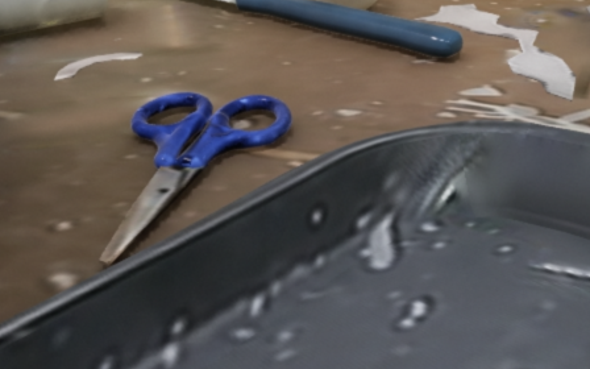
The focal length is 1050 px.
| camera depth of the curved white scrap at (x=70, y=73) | 393 mm |
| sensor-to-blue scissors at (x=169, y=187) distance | 294 mm |
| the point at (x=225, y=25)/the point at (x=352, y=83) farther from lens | the point at (x=225, y=25) |
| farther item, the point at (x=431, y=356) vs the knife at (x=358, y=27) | the knife at (x=358, y=27) |
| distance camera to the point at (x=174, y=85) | 381 mm |
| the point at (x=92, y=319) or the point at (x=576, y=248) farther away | the point at (x=576, y=248) |
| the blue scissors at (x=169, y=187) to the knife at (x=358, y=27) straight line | 148 mm |
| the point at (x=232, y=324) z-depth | 226 mm |
